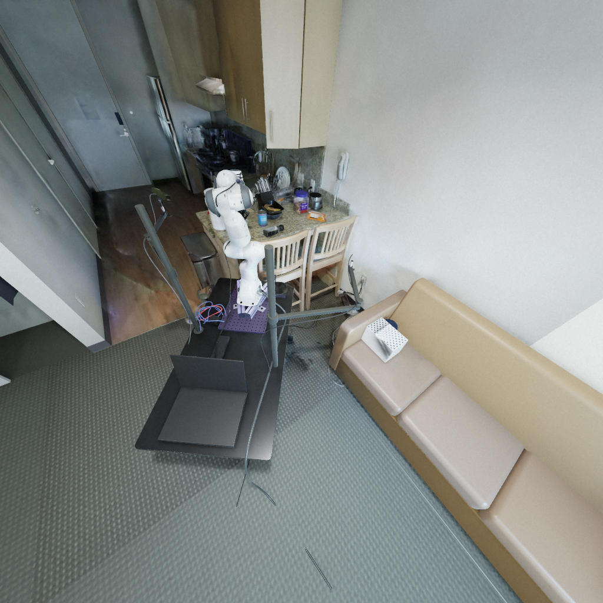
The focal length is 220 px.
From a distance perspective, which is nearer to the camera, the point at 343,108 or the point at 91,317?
the point at 343,108

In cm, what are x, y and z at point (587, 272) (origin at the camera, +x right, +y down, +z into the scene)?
(134.2, -13.4, 102.6)

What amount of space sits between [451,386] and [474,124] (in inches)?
61.53

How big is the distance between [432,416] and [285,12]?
2677mm

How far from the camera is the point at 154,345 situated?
2106 mm

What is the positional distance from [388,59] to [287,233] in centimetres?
123.9

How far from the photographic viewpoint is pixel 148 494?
138.8 centimetres

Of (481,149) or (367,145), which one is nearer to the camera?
(481,149)

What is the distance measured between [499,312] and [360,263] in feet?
3.82

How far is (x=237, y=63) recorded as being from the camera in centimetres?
215.0

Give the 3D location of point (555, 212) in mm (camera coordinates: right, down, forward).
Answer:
(1204, -421, 1038)

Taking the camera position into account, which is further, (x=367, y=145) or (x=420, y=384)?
(x=367, y=145)

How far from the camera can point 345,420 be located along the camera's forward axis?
68.94 inches

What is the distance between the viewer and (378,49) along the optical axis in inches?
54.49

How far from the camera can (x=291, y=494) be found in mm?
1429

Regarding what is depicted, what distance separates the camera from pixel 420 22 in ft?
3.85

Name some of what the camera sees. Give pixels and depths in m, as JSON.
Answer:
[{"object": "laptop", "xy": [211, 416], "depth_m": 1.035}, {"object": "kitchen cupboard", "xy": [281, 56], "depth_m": 1.489}, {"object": "pedal bin", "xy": [199, 242], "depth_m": 2.191}, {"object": "dotted box", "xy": [390, 340], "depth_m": 1.536}, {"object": "wooden chair", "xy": [322, 252], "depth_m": 2.049}]

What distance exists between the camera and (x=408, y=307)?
1.67 meters
